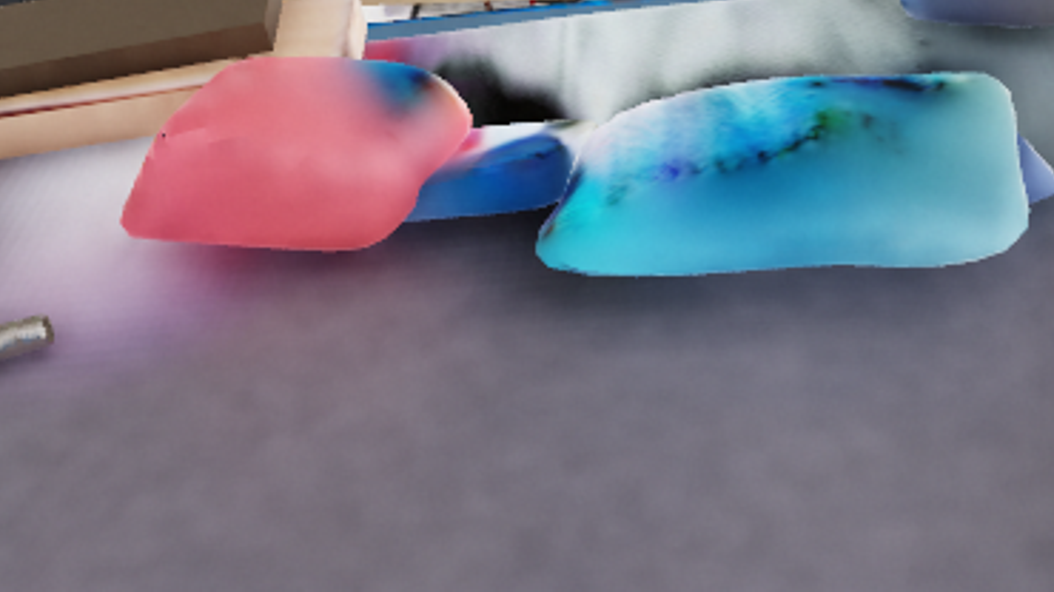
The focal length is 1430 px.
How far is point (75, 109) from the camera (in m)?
0.546
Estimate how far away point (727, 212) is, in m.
0.397
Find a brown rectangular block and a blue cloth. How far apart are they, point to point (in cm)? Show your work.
Brown rectangular block: at (109, 32), depth: about 56.2 cm
Blue cloth: at (912, 200), depth: about 39.2 cm
Gap in the image plane: about 28.7 cm
Depth gap = 56.2 - 39.2 = 17.0 cm
Distance = sqrt(gap in the image plane^2 + depth gap^2) = sqrt(28.7^2 + 17.0^2) = 33.4 cm
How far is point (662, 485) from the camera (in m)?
0.373
